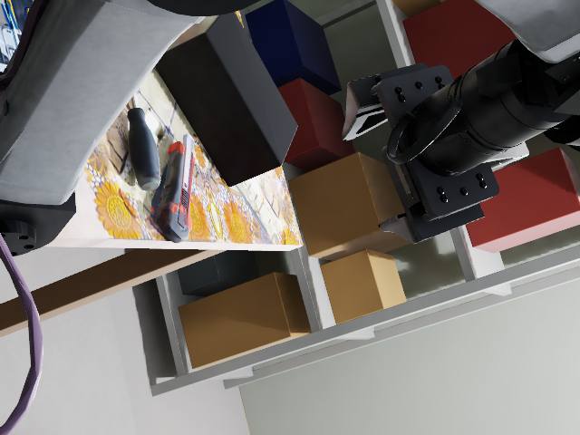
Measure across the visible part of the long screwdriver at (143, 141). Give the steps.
Real size ≈ 2.9 cm
Edge pixels: (128, 145), (154, 140)
Size in pixels = sqrt((154 - 128)^2 + (145 - 140)^2) = 26 px
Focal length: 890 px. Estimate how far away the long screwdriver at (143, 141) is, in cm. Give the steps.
Distance = focal length * real size / size in pixels = 890 * 2.9 / 26 = 99.3 cm
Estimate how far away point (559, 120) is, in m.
0.53
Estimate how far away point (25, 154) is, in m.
0.47
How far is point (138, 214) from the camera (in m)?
0.96
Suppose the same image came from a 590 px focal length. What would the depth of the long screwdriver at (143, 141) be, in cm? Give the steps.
Distance = focal length * real size / size in pixels = 590 * 2.9 / 26 = 65.8 cm
